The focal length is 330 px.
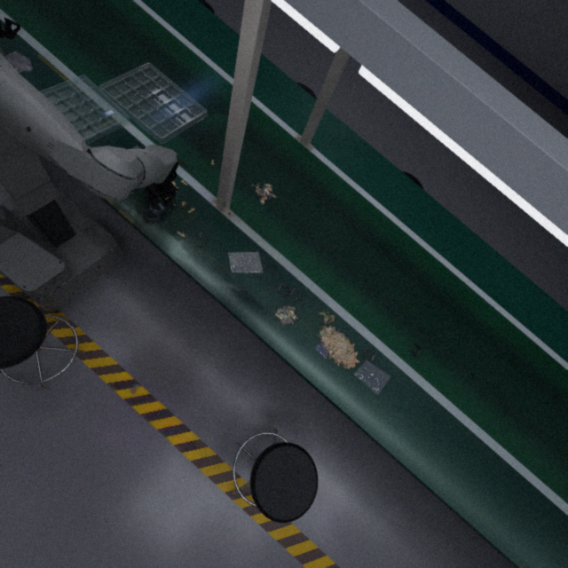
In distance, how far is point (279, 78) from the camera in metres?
1.869

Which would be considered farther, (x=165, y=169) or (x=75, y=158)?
(x=165, y=169)

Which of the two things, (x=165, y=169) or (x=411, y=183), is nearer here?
(x=165, y=169)

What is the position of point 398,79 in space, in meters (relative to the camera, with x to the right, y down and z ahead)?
(0.154, -0.276, 0.439)

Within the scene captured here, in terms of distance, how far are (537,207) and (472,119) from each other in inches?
5.85

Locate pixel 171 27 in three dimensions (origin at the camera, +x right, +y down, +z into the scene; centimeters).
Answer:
(-61.5, -140.2, 178.1)

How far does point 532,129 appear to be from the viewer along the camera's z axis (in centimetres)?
40.4

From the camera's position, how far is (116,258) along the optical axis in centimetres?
189.9

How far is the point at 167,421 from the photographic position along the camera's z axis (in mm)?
1778

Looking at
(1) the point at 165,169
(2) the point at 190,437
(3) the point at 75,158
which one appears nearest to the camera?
(3) the point at 75,158

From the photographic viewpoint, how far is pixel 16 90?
2.281 ft

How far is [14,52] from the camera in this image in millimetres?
1439

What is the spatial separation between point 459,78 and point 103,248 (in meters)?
1.830

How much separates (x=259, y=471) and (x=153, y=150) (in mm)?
1301

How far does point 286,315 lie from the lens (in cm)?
133.6

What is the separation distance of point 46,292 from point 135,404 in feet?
2.394

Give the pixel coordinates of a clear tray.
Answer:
[146, 104]

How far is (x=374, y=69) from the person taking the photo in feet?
1.473

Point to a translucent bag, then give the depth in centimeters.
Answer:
(252, 258), 139.7 centimeters
